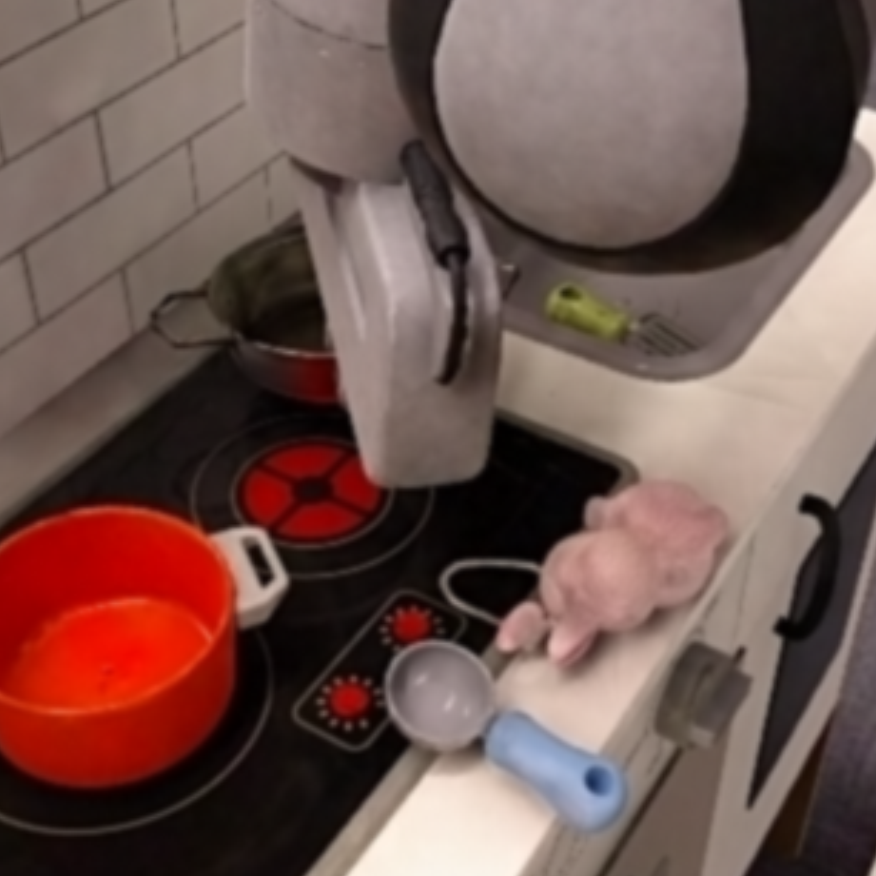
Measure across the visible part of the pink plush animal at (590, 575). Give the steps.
Physical span ≈ 8.7 cm
Opposite edges: (494, 622), (724, 512)
Apparent span = √((724 - 494)² + (622 - 512)²) = 255 px
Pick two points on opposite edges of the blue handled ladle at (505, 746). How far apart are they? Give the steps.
Physical span ≈ 8.4 cm
Opposite edges: (393, 660), (610, 826)
Apparent span = √((610 - 393)² + (826 - 660)²) = 273 px
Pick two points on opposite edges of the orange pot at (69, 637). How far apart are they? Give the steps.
Physical span ≈ 8.8 cm
Opposite edges: (13, 761), (143, 508)
Apparent span = √((143 - 13)² + (761 - 508)²) = 284 px
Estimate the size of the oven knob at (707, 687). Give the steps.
Physical span ≈ 3.8 cm
Opposite edges: (679, 744), (724, 653)
Apparent span = √((724 - 679)² + (744 - 653)²) = 102 px
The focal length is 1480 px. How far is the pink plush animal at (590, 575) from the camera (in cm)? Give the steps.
Depth = focal length · physical span / apparent span = 1480 · 8.7 / 255 = 50.5 cm
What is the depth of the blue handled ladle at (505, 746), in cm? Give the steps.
Depth = focal length · physical span / apparent span = 1480 · 8.4 / 273 = 45.5 cm
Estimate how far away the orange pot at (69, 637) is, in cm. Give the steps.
Depth = focal length · physical span / apparent span = 1480 · 8.8 / 284 = 45.9 cm
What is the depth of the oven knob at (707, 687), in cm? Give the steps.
Depth = focal length · physical span / apparent span = 1480 · 3.8 / 102 = 55.1 cm
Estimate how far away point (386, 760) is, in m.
0.460
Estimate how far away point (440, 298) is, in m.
0.396
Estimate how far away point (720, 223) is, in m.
0.296
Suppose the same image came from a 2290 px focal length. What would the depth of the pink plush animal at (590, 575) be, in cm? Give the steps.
Depth = focal length · physical span / apparent span = 2290 · 8.7 / 255 = 78.1 cm
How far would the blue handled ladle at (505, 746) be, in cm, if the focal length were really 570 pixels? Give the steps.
Depth = focal length · physical span / apparent span = 570 · 8.4 / 273 = 17.5 cm
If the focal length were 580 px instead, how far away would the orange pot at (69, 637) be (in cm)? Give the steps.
Depth = focal length · physical span / apparent span = 580 · 8.8 / 284 = 18.0 cm
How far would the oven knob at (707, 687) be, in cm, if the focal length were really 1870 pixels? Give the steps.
Depth = focal length · physical span / apparent span = 1870 · 3.8 / 102 = 69.7 cm
